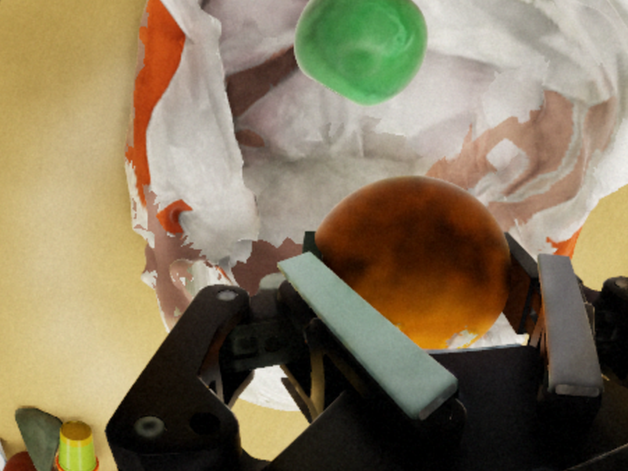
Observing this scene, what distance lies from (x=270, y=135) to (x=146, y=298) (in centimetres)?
17.4

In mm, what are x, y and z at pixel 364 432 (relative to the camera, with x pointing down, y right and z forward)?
(35, 9, 77)

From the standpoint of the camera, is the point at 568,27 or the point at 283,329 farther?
the point at 568,27

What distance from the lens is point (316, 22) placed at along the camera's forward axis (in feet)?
0.723

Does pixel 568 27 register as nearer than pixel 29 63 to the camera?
Yes

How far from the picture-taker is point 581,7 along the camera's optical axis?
19.6 cm

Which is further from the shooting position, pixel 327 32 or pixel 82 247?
pixel 82 247

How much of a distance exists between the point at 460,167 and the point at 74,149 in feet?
0.961

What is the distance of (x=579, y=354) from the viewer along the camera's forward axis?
0.079 meters

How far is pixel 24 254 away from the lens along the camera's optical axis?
354 millimetres

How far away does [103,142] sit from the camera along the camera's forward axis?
316 millimetres

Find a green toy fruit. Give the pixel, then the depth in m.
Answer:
(362, 21), 0.211 m

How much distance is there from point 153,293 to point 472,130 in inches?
11.04

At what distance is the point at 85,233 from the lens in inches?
13.57

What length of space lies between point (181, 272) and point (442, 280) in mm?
158

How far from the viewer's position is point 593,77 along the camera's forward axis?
0.741 feet

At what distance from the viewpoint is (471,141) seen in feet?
1.023

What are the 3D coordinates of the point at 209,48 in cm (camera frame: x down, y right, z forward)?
(-10.9, -6.2, 25.0)
